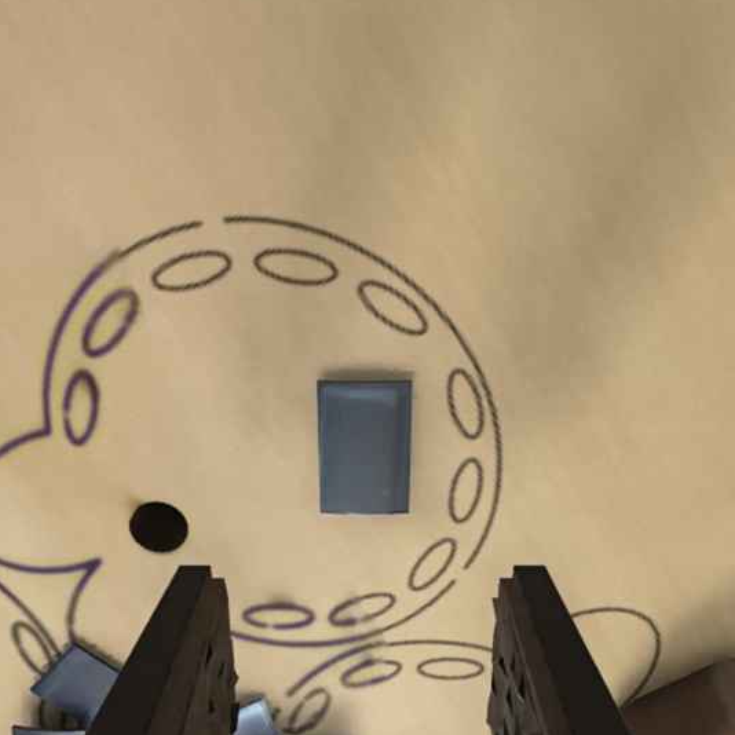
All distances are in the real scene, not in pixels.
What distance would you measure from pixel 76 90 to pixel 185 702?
81 millimetres

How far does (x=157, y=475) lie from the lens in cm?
11.0

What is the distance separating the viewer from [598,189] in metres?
0.09

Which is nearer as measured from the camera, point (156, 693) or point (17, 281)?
point (156, 693)

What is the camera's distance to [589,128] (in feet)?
0.30

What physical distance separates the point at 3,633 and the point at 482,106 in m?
0.13

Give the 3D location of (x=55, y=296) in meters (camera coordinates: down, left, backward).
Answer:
(-0.011, 0.049, -0.099)

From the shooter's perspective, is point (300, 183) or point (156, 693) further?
point (300, 183)

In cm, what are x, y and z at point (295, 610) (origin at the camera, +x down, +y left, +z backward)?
(4.6, 1.4, -11.9)

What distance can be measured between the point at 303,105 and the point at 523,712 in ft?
0.27

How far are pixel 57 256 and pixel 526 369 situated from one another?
0.08m

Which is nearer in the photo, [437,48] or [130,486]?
[437,48]

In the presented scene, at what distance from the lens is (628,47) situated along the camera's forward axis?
0.285 feet

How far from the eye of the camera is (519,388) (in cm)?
10.4

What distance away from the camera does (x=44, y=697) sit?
0.407ft

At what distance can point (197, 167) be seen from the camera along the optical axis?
9.2cm

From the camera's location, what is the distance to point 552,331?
101 mm
